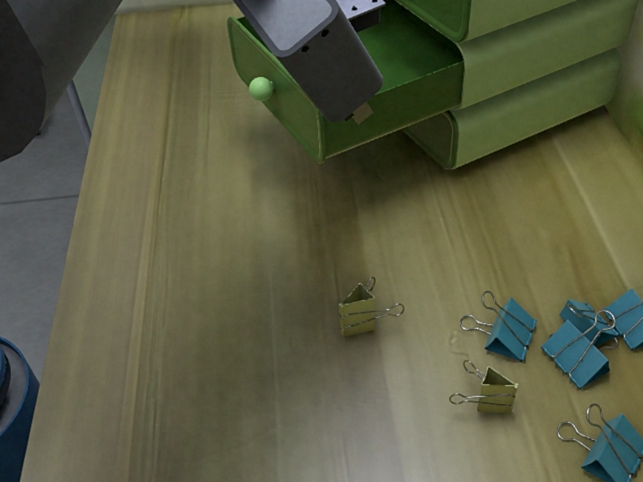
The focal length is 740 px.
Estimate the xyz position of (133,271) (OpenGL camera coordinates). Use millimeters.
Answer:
(-176, -28, -687)

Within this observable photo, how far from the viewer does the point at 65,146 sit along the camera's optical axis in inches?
81.34

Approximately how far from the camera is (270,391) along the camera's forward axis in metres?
0.585

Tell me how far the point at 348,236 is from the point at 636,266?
0.258 meters

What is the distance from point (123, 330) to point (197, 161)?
0.756 feet

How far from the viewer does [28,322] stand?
5.313ft

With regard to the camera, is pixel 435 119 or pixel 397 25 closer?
pixel 435 119

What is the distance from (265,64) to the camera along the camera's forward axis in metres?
0.684

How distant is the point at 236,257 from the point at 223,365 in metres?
0.122

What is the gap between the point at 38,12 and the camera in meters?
0.159

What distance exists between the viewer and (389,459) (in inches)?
21.19

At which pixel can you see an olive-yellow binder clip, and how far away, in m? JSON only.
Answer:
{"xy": [353, 306], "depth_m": 0.595}

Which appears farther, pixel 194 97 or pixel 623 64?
pixel 194 97

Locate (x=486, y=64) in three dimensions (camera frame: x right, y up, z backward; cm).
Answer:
(14.8, 15.9, -66.8)

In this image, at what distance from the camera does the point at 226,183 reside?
0.768m

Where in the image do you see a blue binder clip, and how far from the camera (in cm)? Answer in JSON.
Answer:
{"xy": [627, 305], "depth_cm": 60.7}

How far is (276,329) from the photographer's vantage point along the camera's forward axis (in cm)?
62.9

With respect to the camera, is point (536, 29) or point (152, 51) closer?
point (536, 29)

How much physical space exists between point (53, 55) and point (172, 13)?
92.2cm
